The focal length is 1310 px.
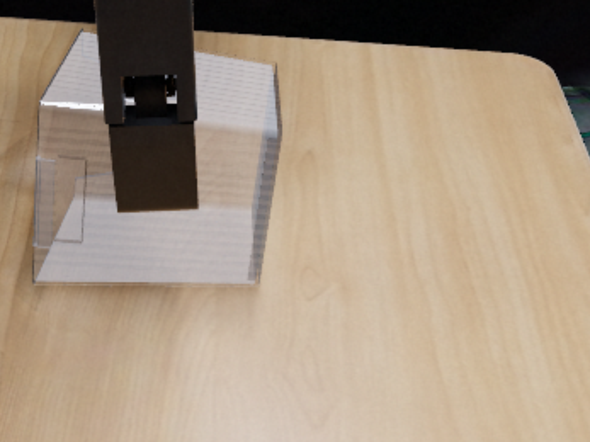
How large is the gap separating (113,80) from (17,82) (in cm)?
29.9

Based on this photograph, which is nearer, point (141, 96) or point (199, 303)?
point (141, 96)

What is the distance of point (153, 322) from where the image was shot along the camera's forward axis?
663 mm

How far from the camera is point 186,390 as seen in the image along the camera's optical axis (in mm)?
622

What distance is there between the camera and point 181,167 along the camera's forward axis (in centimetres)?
60.3

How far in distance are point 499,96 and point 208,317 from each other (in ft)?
1.07

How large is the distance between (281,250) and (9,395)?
0.18 m

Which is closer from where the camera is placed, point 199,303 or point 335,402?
point 335,402

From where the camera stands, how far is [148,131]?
58.9 centimetres

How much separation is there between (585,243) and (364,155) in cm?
15.0

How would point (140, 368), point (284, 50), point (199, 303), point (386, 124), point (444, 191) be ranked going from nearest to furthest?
point (140, 368) → point (199, 303) → point (444, 191) → point (386, 124) → point (284, 50)

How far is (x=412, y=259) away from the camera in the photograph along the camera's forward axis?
0.73 m

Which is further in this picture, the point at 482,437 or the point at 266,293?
the point at 266,293

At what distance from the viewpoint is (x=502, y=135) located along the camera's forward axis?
0.85 m

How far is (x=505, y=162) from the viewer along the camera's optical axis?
2.710 ft

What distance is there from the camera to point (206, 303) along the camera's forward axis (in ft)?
2.23

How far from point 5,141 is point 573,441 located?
1.264 ft

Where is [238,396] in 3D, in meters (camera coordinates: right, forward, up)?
(-0.026, 0.621, -0.083)

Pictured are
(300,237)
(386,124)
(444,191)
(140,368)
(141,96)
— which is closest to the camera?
(141,96)

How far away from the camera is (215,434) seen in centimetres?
59.8

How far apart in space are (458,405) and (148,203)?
176mm

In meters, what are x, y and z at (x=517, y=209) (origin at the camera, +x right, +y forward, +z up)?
(0.133, 0.780, 0.007)

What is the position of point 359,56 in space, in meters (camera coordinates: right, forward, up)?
(0.046, 0.932, 0.116)
